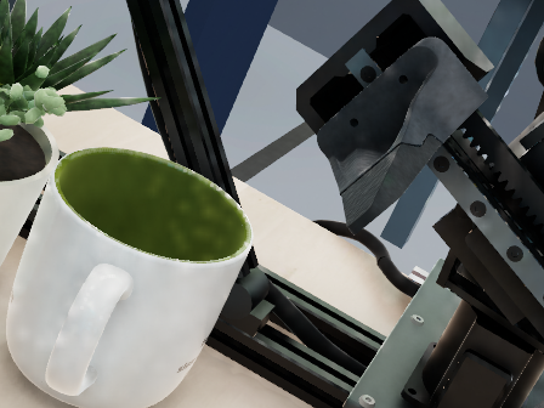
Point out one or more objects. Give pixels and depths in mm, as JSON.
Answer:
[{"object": "white coffee mug", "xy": [136, 232], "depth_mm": 575}]

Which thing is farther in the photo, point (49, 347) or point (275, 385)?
point (275, 385)

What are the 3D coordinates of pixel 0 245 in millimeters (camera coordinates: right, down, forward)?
(-132, 21, 558)

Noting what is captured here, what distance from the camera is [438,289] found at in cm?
70.8

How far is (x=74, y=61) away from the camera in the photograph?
56.9cm

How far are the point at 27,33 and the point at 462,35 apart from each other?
258 millimetres

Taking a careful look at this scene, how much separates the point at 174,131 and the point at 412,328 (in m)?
0.19

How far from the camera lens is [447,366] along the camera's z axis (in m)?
0.57

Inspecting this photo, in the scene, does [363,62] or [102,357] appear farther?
[102,357]

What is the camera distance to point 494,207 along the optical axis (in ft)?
1.22

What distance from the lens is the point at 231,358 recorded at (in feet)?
1.98

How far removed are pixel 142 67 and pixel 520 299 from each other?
28.3 cm

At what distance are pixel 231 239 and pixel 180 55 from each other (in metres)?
0.10

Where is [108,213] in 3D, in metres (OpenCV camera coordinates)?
(-0.082, 0.005, 0.566)

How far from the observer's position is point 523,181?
0.37 metres

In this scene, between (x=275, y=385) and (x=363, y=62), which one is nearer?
(x=363, y=62)

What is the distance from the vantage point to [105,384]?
50.8 cm

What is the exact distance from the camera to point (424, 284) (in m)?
0.71
